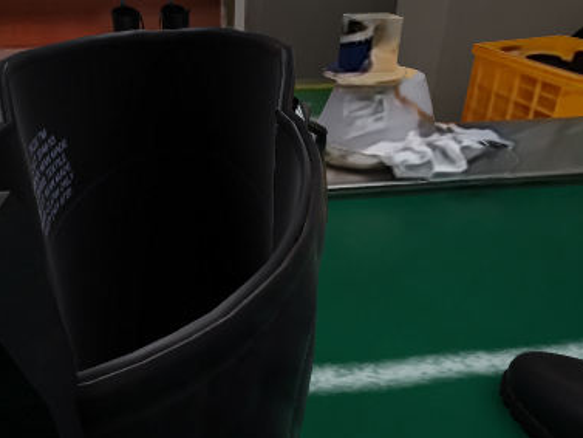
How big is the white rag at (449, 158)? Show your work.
True size ≈ 18.0 cm
Endpoints: (391, 158), (518, 158)
Size in pixels = 518 − 391 = 127 px
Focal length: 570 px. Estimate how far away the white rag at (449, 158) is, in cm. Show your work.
Depth = focal length × true size / size in pixels = 570 × 18.0 / 127 = 80.8 cm
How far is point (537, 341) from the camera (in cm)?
54.6
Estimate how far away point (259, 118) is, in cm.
13.9
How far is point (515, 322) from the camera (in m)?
0.571
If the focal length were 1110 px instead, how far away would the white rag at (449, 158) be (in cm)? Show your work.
Depth = focal length × true size / size in pixels = 1110 × 18.0 / 127 = 157.3 cm
